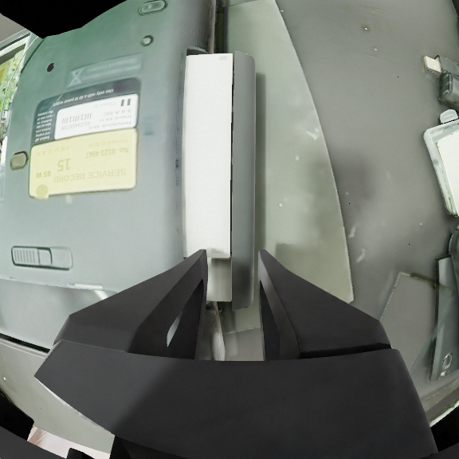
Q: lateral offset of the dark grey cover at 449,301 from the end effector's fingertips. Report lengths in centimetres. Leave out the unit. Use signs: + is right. +16
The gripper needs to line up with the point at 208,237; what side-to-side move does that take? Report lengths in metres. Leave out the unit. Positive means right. -0.01
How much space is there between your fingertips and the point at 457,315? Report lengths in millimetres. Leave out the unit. 192
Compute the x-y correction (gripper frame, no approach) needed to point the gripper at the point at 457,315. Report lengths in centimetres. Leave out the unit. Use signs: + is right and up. (+18, -7)
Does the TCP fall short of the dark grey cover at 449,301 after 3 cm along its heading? no
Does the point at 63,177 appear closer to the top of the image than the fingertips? yes
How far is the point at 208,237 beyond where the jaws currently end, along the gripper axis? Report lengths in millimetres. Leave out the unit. 7
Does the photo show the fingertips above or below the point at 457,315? above
